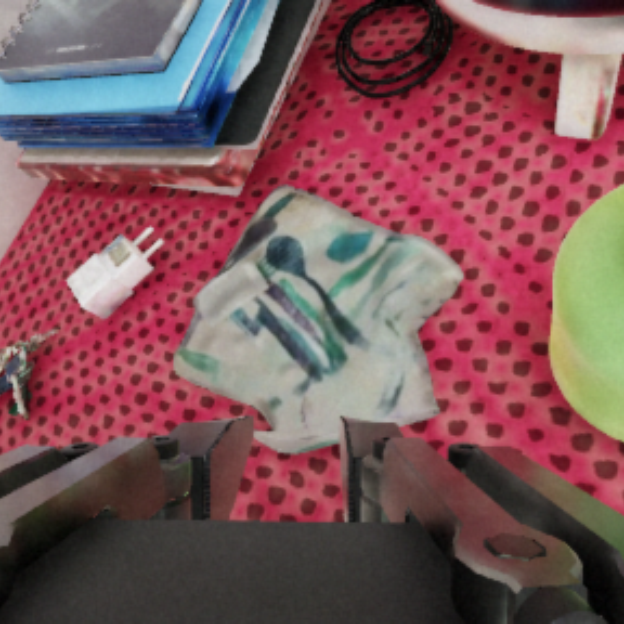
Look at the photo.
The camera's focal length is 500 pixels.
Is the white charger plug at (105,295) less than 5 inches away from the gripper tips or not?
Nope.

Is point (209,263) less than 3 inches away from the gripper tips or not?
Nope.

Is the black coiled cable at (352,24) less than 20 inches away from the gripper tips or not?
Yep.

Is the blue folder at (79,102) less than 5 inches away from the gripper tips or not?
Nope.

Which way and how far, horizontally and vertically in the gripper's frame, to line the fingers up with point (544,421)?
4.3 inches right / 0.6 inches down.

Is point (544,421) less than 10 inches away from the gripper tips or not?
Yep.

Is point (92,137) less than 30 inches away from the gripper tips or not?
Yep.

